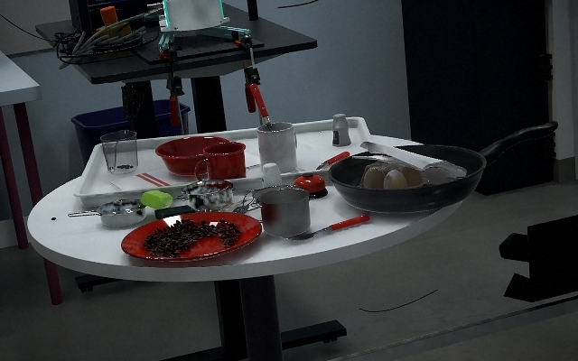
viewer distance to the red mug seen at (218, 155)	8.5 feet
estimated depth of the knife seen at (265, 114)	9.0 feet
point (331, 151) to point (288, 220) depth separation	1.8 feet
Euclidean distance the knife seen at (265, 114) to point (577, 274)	2.6 feet
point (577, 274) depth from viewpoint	7.4 feet
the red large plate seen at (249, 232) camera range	7.5 feet
